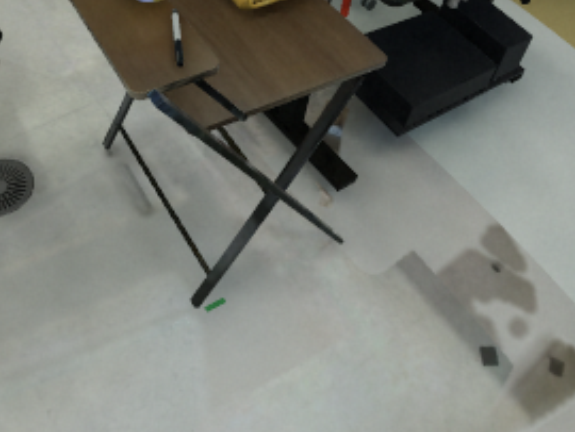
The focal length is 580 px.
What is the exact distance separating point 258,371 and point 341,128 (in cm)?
91.1

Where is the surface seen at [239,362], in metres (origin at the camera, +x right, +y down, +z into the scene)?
(-0.116, 0.377, 1.441)

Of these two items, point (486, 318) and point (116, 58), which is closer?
point (116, 58)

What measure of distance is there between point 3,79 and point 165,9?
1291 millimetres

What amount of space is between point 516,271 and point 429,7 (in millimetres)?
1262

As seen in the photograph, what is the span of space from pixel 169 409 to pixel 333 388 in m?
0.417

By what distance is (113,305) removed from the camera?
1.471 m

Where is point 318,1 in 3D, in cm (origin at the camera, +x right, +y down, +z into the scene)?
(7.6, -46.4, 119.2)

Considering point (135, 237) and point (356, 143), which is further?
point (356, 143)

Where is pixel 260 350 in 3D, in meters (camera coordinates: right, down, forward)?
(-0.064, 0.349, 1.471)

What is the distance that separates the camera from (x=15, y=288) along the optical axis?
1443mm

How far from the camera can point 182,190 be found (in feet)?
5.638

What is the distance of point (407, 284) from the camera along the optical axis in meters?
1.651

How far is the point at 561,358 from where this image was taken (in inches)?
62.05

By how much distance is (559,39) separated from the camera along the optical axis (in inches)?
100.50

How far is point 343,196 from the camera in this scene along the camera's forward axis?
1.797 meters

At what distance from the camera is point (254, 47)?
1.068 meters

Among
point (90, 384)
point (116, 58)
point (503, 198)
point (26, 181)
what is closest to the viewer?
point (116, 58)

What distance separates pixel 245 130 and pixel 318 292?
0.622m

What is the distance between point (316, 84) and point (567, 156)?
1.475 m

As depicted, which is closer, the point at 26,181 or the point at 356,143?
the point at 26,181

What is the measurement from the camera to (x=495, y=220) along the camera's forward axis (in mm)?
1836

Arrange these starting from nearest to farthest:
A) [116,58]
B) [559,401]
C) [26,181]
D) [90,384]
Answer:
[116,58]
[90,384]
[559,401]
[26,181]
